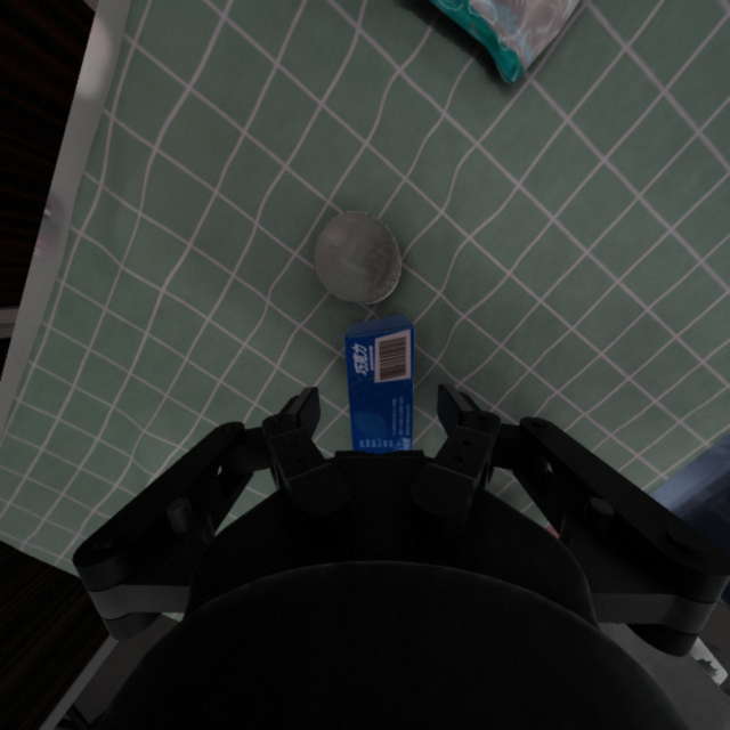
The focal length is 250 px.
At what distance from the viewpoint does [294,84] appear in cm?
18.1

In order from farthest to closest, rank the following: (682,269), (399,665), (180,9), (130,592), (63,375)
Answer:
(63,375) → (682,269) → (180,9) → (130,592) → (399,665)

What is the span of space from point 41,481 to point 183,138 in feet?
1.361

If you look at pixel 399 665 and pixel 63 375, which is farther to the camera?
pixel 63 375

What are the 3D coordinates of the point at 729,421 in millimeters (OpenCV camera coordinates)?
(360, 56, 246)

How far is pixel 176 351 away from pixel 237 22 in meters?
0.255

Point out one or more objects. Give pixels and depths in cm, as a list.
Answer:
- blue cookie box (368, 389): 18.4 cm
- small round jar (364, 272): 18.1 cm

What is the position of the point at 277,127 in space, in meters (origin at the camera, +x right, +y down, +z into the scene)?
(-0.066, -0.181, 0.189)

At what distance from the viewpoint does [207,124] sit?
0.190 m

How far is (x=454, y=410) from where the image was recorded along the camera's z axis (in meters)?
0.118

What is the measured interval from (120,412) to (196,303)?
0.156 m

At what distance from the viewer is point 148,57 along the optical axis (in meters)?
0.179

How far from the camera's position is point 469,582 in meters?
0.025

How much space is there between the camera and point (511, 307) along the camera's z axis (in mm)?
221

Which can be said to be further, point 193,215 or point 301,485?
point 193,215

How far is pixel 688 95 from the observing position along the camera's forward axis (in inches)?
6.90

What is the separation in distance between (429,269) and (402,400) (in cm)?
11.6

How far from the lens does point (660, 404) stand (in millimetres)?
243
